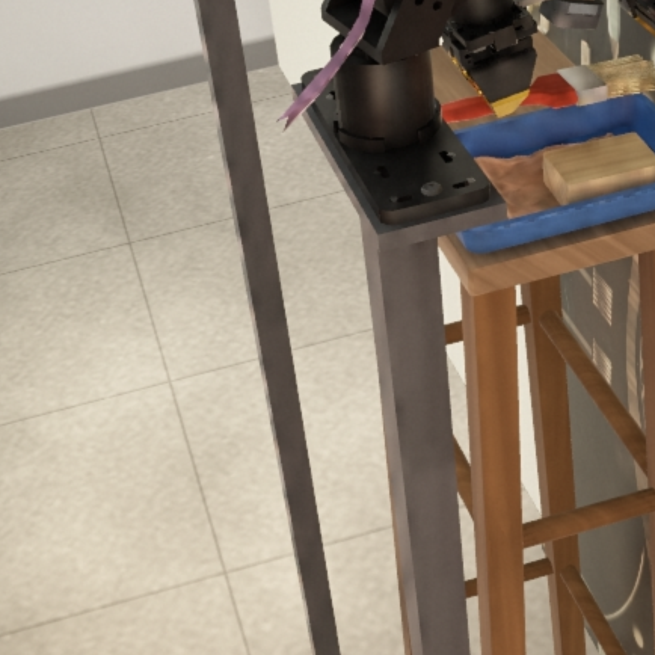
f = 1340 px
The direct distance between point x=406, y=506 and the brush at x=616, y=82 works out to 427 millimeters.
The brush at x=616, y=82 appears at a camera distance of 1181 millimeters.
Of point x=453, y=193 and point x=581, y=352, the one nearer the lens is point x=453, y=193.
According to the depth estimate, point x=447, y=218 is 789 millimeters from the camera.
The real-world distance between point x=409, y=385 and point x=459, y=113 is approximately 308 millimeters.
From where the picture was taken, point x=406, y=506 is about 1037 millimeters away.
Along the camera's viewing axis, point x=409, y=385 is 968 millimeters out.
